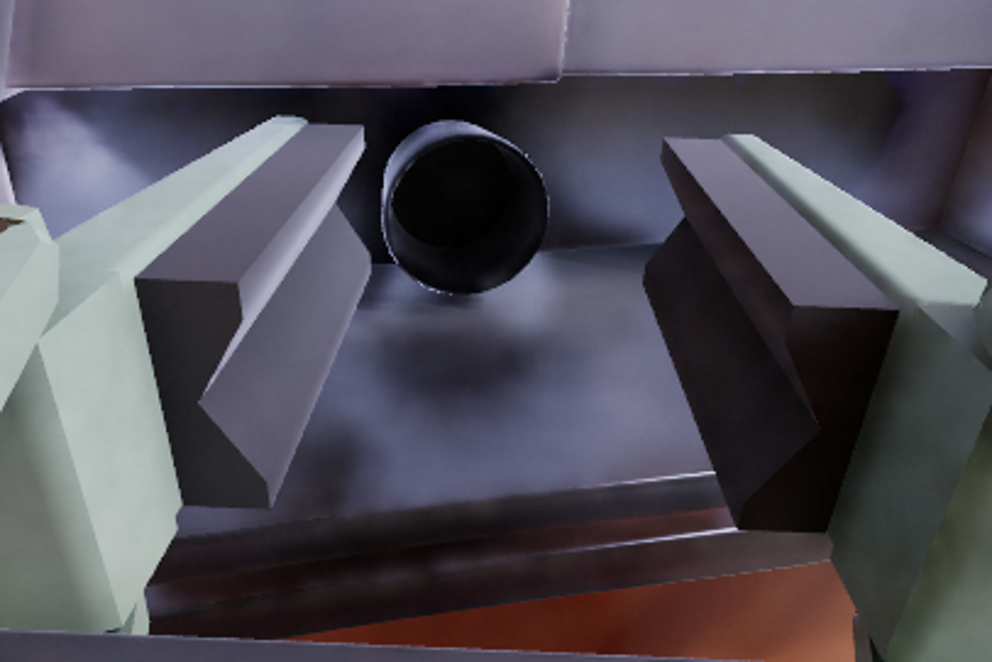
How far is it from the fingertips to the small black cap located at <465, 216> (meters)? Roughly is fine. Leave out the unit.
0.04
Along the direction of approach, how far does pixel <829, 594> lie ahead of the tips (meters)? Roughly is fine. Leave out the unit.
0.08
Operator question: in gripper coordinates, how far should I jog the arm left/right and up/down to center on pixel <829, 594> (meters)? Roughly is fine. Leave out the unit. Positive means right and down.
[0.11, 0.17]
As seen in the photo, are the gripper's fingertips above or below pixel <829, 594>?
above
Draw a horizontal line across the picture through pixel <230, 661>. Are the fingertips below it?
no
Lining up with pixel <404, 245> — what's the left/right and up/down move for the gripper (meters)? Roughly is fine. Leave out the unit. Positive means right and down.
[-0.02, 0.02]
